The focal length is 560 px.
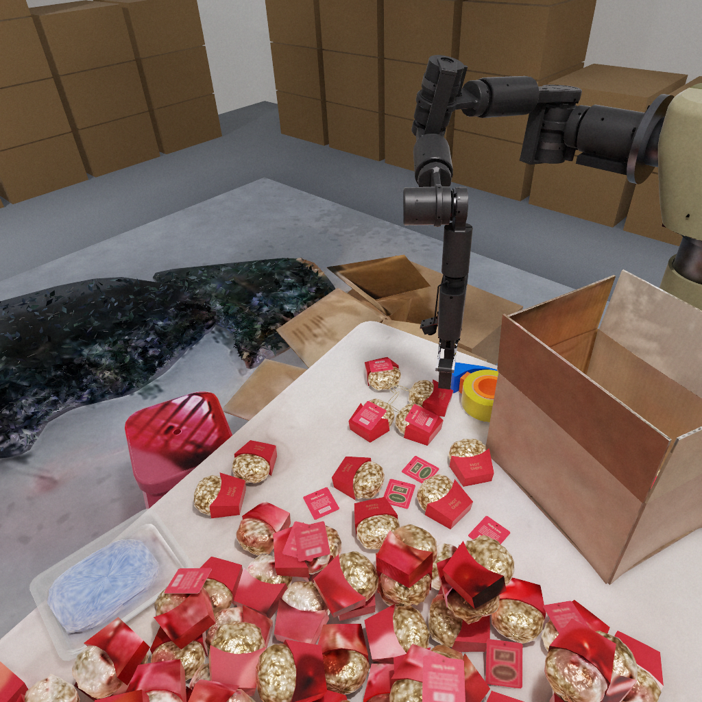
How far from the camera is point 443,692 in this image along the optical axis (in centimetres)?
65.9

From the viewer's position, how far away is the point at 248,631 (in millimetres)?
771

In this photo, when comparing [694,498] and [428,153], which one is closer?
[694,498]

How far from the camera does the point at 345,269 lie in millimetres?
2437

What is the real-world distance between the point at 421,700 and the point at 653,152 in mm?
1021

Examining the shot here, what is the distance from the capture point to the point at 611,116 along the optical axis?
1105mm

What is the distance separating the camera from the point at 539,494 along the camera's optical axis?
979 millimetres

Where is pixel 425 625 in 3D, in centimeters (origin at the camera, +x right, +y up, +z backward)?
(10.7, -39.6, -80.1)

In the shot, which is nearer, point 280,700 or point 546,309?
point 280,700

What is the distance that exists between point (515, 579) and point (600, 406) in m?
0.309

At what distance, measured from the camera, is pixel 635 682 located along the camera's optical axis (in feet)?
2.274

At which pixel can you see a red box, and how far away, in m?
(297,567), 0.845 m

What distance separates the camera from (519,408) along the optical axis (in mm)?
942

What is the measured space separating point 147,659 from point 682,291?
3.814 ft

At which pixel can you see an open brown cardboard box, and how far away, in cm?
[556, 384], 82.4 cm

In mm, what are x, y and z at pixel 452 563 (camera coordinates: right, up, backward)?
(139, -293, -765)

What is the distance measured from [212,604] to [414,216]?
2.211 feet

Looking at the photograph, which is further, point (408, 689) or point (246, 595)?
point (246, 595)

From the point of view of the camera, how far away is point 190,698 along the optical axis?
682mm
